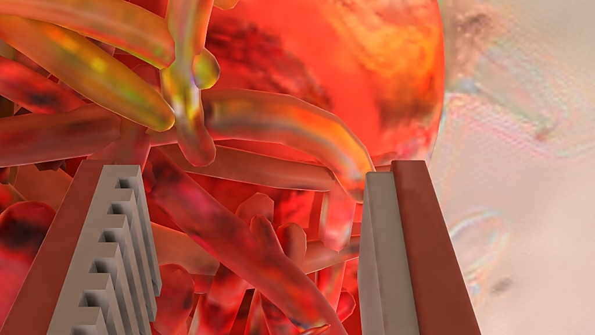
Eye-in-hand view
In this picture, how far from the camera is the point at [222, 141]?
Around 14.2 cm
Camera distance of the point at [16, 31]?
Around 10.2 cm
closer one? the point at [110, 229] / the point at [319, 280]
The point at [110, 229]
What is the depth value of the point at [182, 75]?
Around 11.2 cm
What's the z-distance of the point at [155, 287] from the camera?
Around 8.8 cm
Does the gap between the lens and the point at [78, 245] exceed 13 cm?
No
